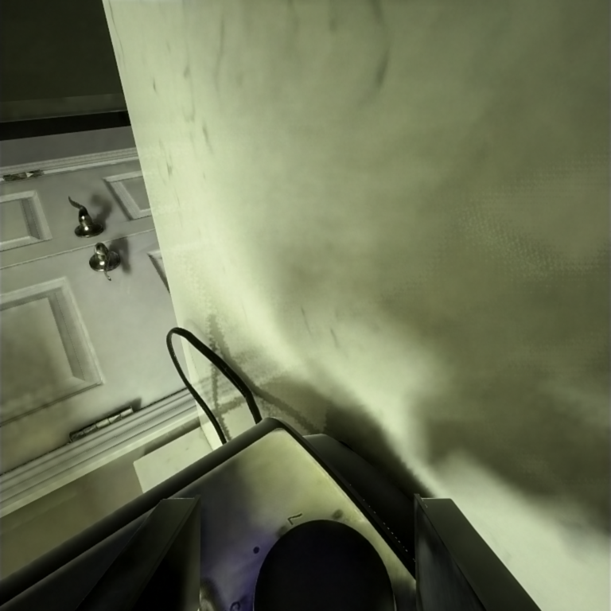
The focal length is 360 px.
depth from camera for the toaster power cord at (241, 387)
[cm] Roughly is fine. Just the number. 23
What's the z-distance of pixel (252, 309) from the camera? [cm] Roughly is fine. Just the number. 17
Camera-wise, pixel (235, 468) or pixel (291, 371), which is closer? pixel (235, 468)
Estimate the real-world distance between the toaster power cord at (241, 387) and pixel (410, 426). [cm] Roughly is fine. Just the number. 15
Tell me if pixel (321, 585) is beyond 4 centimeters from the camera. yes
